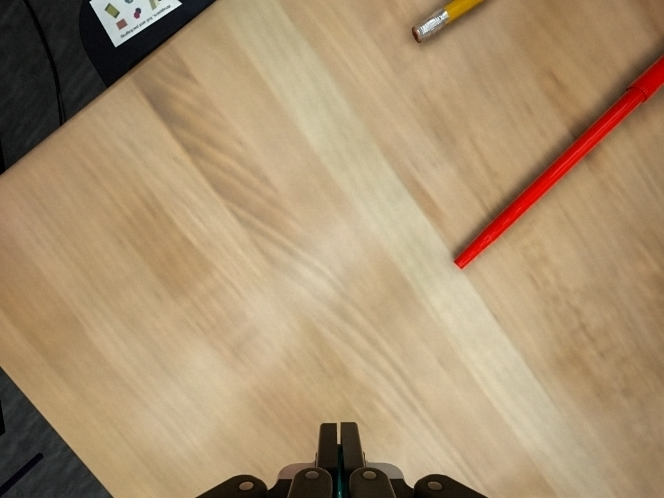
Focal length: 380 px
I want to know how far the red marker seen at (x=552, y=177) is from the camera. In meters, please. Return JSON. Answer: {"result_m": 0.180}
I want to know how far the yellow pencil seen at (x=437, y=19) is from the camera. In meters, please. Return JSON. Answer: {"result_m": 0.173}
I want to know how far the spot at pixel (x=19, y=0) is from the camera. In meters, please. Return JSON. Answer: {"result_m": 1.118}
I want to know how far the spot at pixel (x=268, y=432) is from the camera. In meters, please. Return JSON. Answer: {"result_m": 0.211}
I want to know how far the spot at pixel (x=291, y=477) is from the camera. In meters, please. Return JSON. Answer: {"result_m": 0.122}
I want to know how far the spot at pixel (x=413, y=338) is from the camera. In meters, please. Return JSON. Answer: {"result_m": 0.202}
